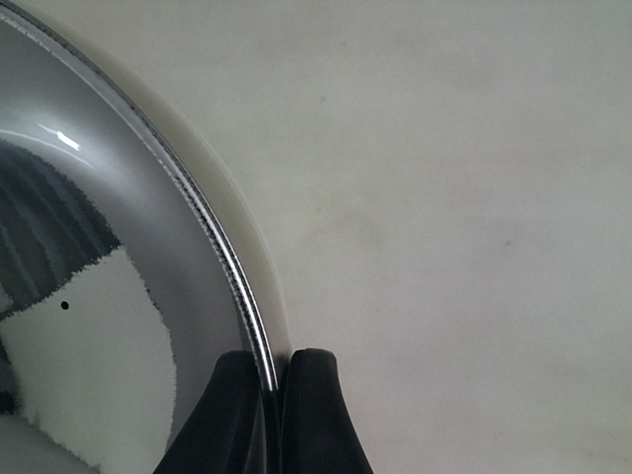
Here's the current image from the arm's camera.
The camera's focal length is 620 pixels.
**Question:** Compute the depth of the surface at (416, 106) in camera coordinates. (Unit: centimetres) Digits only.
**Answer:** 16.8

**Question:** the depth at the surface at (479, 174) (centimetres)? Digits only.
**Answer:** 16.9

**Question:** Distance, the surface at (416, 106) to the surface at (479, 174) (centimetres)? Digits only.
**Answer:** 2.5

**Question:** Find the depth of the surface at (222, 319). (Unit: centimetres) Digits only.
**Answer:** 13.0

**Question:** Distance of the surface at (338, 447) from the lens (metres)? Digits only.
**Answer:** 0.071

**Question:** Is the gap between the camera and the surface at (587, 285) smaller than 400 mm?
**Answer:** yes

